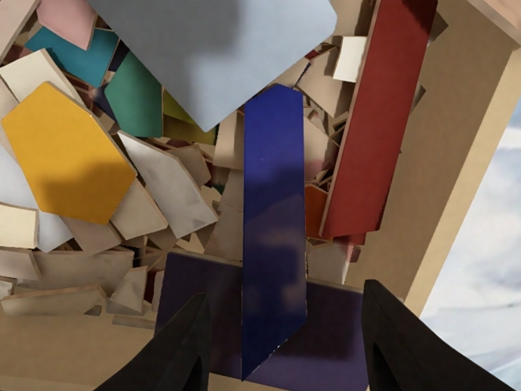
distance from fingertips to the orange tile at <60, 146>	12.5 cm
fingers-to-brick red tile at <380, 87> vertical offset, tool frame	up by 2.8 cm
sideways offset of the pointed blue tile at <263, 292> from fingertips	left by 0.8 cm
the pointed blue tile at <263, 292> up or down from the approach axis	down
